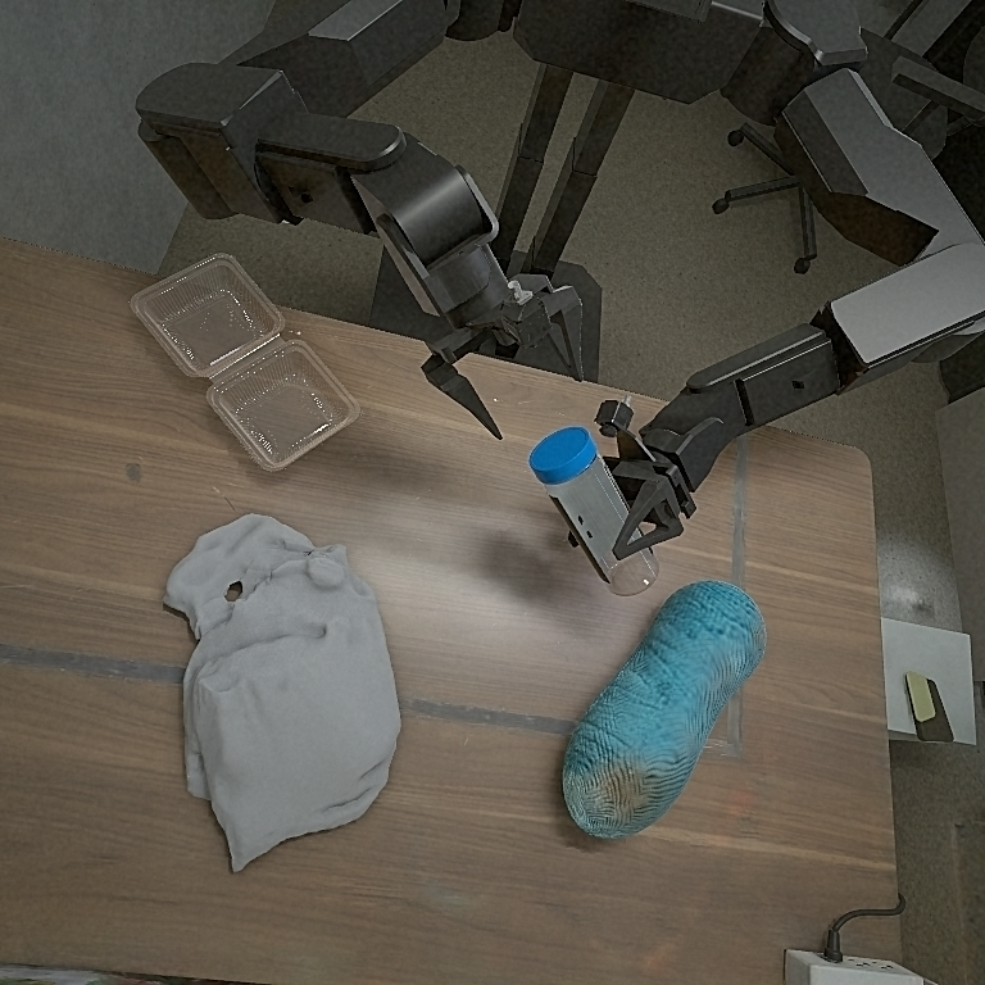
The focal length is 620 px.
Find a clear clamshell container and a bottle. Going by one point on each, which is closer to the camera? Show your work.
Clear clamshell container: at (260, 372), depth ≈ 75.3 cm
Bottle: at (593, 517), depth ≈ 58.9 cm
Depths: 58.9 < 75.3
Answer: bottle
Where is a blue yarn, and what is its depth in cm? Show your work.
Location: (641, 780)
Edge pixels: (585, 831), (733, 586)
Span in pixels = sqrt((733 - 585)^2 + (831 - 586)^2) = 286 px
True span ≈ 31.5 cm
Distance = focal length * true span / span in pixels = 620 * 31.5 / 286 = 68.3 cm
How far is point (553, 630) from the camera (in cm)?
76.1
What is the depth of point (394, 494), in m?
0.773
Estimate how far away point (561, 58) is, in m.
0.736
